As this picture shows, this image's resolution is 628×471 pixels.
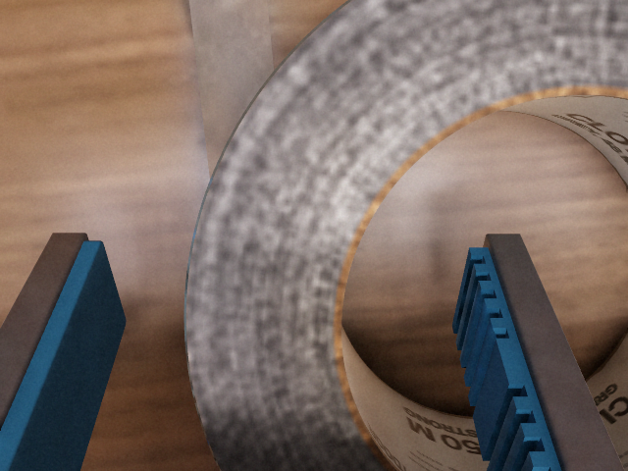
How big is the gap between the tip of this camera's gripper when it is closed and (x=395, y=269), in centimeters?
4.7

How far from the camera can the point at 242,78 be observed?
0.472 feet

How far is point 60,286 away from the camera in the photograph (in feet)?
0.312

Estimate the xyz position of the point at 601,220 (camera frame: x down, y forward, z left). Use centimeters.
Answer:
(-0.4, 14.9, -7.1)

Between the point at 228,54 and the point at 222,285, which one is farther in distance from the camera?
the point at 228,54

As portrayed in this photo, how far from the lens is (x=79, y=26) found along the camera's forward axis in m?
0.142

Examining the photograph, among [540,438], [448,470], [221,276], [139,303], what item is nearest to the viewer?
[540,438]

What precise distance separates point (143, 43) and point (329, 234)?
0.075 metres

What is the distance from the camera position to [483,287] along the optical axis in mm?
97

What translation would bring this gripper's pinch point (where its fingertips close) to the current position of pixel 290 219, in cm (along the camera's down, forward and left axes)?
(-1.1, -1.2, -0.1)

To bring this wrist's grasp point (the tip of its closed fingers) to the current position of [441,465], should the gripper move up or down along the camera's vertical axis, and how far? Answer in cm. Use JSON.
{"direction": "down", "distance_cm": 3.8}

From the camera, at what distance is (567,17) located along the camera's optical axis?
0.095 metres

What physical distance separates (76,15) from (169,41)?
0.073ft

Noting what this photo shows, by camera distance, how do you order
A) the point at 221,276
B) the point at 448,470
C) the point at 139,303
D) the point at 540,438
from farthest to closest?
the point at 139,303, the point at 448,470, the point at 221,276, the point at 540,438

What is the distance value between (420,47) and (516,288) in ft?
0.133

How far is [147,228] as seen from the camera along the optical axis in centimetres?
14.9

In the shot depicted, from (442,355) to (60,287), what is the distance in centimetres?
9.6

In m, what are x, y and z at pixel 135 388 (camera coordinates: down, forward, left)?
(0.039, 0.155, 0.045)

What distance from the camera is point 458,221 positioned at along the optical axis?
149 millimetres

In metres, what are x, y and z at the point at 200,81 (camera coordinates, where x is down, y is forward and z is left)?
(-0.036, 0.144, 0.027)

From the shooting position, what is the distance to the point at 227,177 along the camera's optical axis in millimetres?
98

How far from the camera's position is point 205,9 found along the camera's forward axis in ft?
0.464

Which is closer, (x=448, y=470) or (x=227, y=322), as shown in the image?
(x=227, y=322)

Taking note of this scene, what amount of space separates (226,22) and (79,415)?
0.303 feet

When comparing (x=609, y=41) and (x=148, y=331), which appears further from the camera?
(x=148, y=331)

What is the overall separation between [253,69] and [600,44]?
0.077 metres

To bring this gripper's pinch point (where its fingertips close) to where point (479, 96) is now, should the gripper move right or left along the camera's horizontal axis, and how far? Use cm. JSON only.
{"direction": "right", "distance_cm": 3.1}
